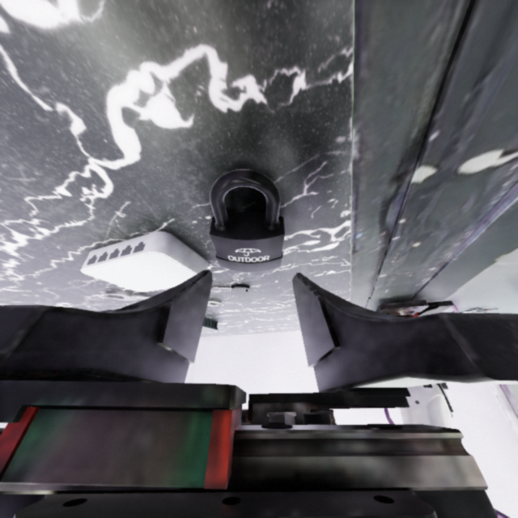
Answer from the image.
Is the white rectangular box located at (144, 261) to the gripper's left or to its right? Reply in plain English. Left for the white rectangular box located at (144, 261).
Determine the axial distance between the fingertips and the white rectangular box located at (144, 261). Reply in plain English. Estimated 0.012 m.
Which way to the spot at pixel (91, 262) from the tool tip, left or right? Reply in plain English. Hmm, left.
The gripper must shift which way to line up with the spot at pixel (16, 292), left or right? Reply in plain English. Left, judging by the image.
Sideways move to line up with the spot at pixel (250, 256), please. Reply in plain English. 0.001 m to the left or so.
